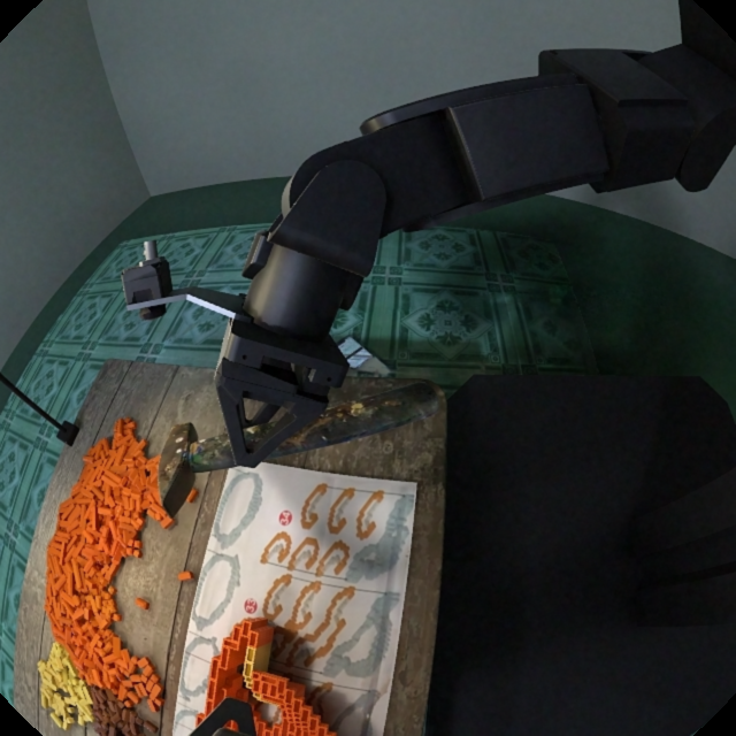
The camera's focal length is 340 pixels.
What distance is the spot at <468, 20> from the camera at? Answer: I'd say 29.8 inches.
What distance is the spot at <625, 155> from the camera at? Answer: I'd say 5.5 inches.
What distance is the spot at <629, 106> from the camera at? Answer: I'd say 4.6 inches.
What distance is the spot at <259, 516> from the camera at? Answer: I'd say 11.0 inches.
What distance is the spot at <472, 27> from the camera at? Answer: I'd say 30.7 inches.
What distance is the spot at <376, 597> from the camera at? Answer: I'd say 9.2 inches.
